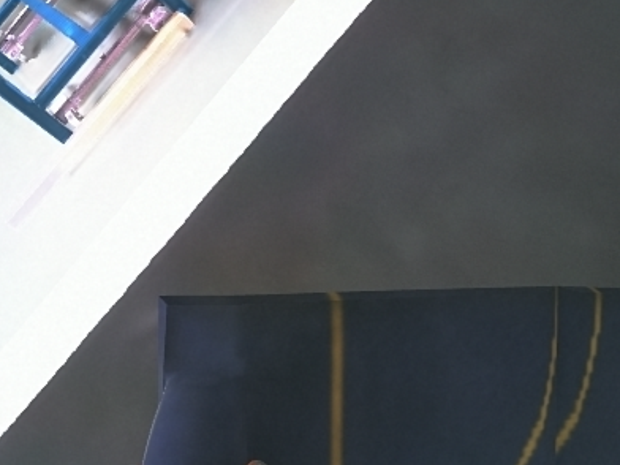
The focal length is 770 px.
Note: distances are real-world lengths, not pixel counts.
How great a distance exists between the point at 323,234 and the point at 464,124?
152 mm

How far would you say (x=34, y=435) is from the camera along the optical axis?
0.793 m

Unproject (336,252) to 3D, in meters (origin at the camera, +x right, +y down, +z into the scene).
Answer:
(0.022, 0.017, 0.673)

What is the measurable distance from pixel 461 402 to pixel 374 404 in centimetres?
2.1

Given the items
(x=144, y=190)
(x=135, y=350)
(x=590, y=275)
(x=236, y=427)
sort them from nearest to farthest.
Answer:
(x=236, y=427) → (x=590, y=275) → (x=135, y=350) → (x=144, y=190)

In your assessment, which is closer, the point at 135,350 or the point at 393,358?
the point at 393,358

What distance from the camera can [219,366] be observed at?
104 mm

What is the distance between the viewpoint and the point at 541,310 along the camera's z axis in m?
0.156

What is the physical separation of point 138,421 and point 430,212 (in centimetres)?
32.8

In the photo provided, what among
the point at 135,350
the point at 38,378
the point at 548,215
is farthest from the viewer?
the point at 38,378

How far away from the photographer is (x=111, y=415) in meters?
0.735

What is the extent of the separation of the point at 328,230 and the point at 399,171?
0.264 ft

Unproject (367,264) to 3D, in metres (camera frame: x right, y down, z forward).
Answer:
(0.047, 0.027, 0.642)

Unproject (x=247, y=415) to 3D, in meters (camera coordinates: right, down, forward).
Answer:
(-0.008, 0.025, 0.104)

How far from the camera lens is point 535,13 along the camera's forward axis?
0.687 m

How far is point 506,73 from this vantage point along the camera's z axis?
2.189 feet

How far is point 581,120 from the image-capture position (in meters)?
0.594

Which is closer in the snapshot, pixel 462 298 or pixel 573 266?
pixel 462 298

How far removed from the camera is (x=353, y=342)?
0.129m

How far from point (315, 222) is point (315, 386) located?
59.0 cm

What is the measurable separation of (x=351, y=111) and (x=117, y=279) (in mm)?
336

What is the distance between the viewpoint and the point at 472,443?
0.147m
